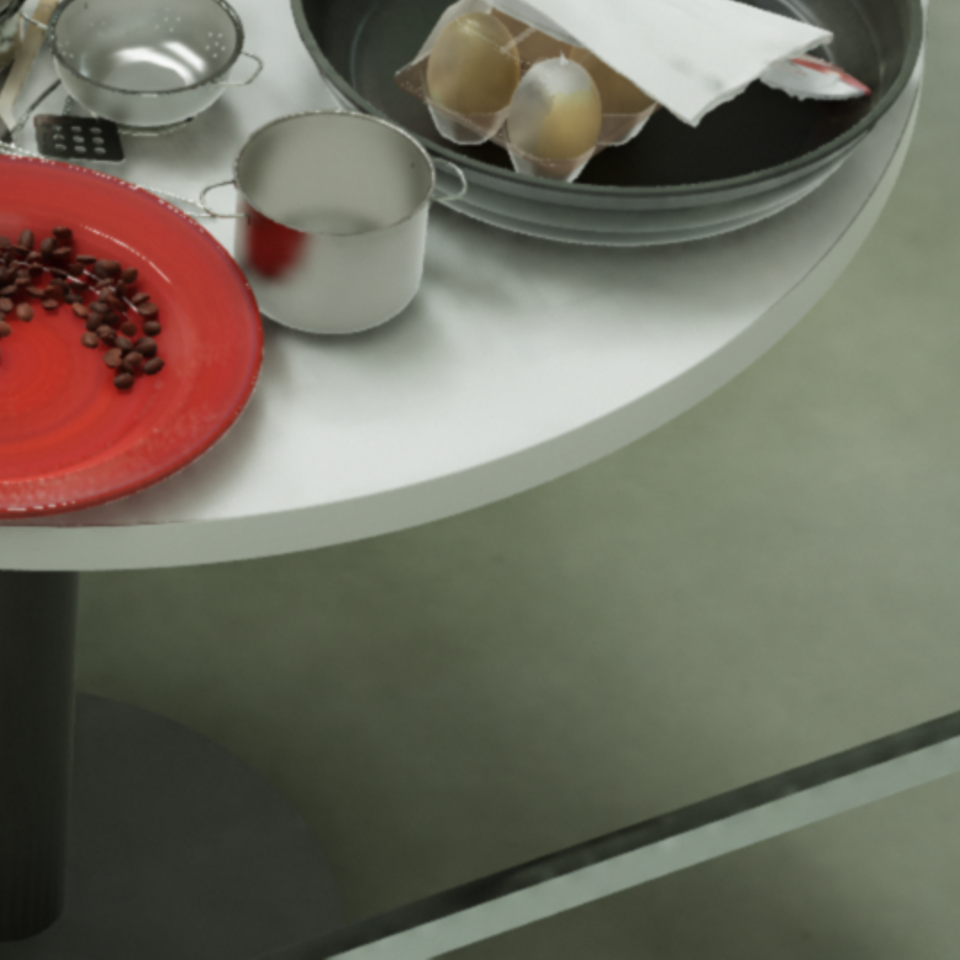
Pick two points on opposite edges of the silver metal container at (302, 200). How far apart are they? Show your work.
Actual span ≈ 10.5 cm
Edges: (235, 154), (419, 280)
Apparent span = √((419 - 235)² + (280 - 154)²) = 223 px
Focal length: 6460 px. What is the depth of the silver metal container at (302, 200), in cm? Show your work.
Depth = focal length · actual span / apparent span = 6460 · 10.5 / 223 = 304.2 cm
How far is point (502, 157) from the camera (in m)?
3.136
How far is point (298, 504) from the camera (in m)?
2.941
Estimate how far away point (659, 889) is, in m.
3.785
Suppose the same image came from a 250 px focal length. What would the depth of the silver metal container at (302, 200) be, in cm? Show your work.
Depth = focal length · actual span / apparent span = 250 · 10.5 / 223 = 11.8 cm
